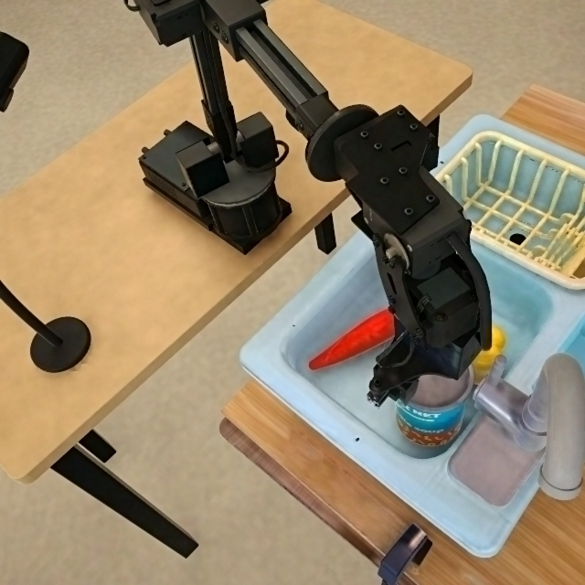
**Depth comparison between the gray faucet handle at <493, 378> and the gray faucet spout at <558, 396>: which is farther?**
The gray faucet handle.

**Tell me how much more distant the spot at pixel <494, 143> is than the yellow dish rack at <576, 261>.**
9.6 cm.

**Please tell me the depth of the orange red carrot at <356, 342> as seen from the camera.**
59.6 cm.

